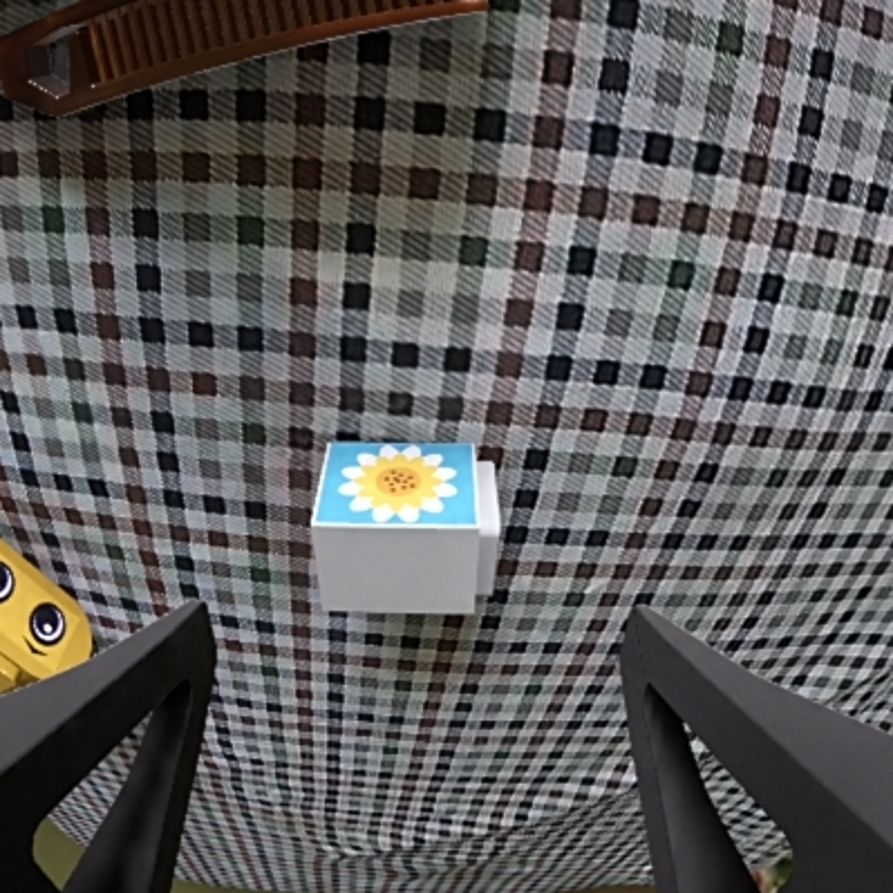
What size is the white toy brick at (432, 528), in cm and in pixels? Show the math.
Actual size ≈ 4.4 cm
Edge pixels: (311, 528), (501, 528)
Apparent size = 501 - 311 = 190 px
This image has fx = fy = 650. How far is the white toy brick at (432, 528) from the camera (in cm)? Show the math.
Distance = focal length · actual size / apparent size = 650 · 4.4 / 190 = 15.1 cm
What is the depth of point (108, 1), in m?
0.11
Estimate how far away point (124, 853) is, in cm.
7.4
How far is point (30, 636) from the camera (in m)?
0.19
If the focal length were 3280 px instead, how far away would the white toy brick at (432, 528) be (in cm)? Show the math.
Distance = focal length · actual size / apparent size = 3280 · 4.4 / 190 = 76.0 cm
